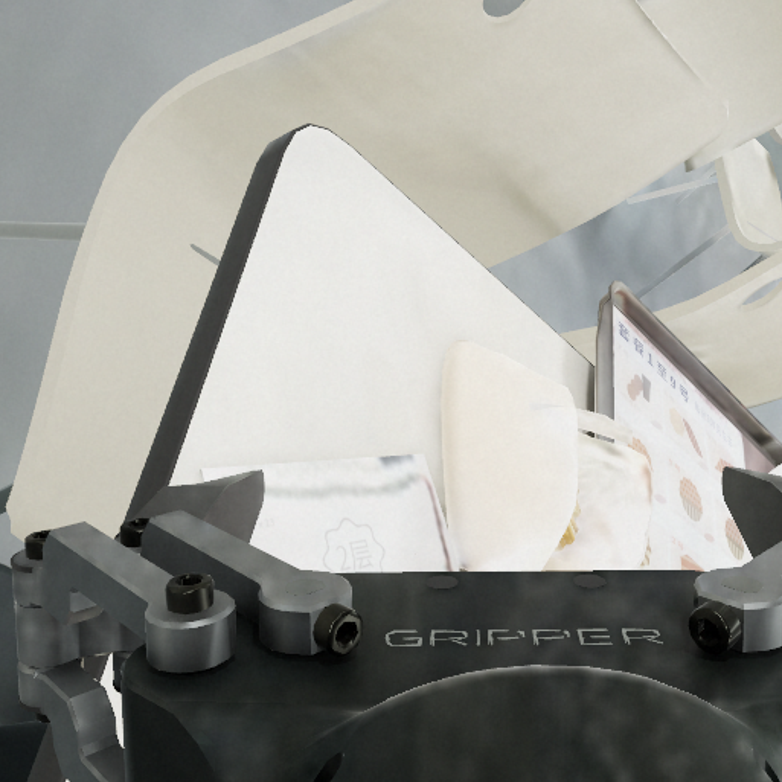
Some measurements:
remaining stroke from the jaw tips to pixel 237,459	26 cm
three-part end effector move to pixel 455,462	1 cm left, then 12 cm down, then 38 cm forward
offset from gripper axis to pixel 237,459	12 cm left, then 8 cm down
